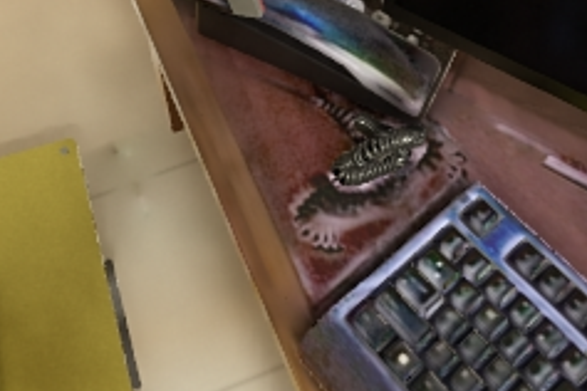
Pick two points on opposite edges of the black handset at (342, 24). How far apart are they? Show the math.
True span ≈ 4.3 cm
Edges: (324, 54), (353, 7)
Span in pixels = √((353 - 324)² + (54 - 7)²) = 55 px
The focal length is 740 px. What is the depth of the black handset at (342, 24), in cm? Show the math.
Depth = focal length × true span / span in pixels = 740 × 4.3 / 55 = 57.9 cm
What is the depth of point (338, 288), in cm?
51.0
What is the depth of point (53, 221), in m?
1.044
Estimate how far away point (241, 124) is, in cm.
57.8
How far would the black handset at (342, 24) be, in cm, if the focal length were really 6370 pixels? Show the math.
Depth = focal length × true span / span in pixels = 6370 × 4.3 / 55 = 498.0 cm
